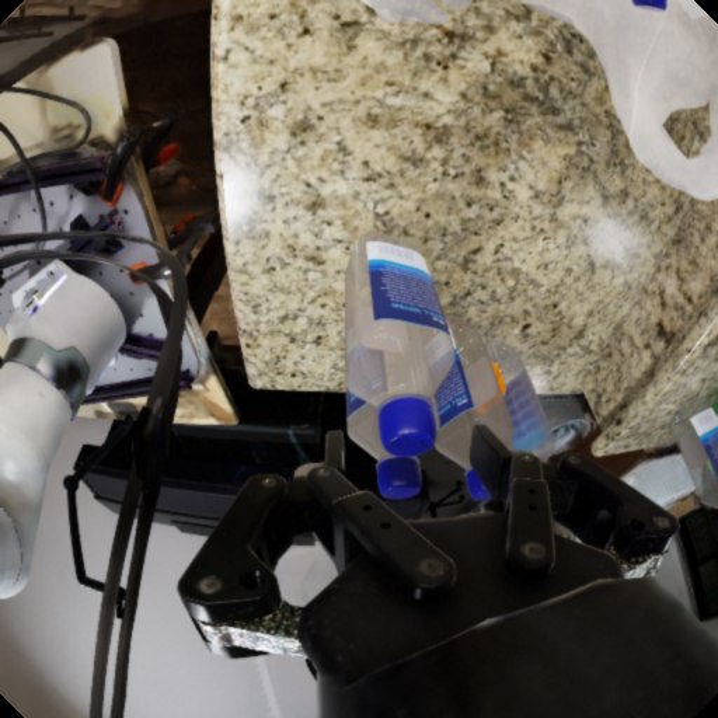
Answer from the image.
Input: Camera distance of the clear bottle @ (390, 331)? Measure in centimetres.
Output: Looks like 18.2 cm.
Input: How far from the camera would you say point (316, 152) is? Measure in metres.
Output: 0.219 m.
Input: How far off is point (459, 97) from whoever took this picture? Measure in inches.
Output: Maybe 7.3 in.
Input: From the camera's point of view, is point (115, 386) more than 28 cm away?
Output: Yes.
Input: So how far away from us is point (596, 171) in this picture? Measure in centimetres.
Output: That's 21.7 cm.
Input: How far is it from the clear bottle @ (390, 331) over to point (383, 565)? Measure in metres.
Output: Approximately 0.130 m.
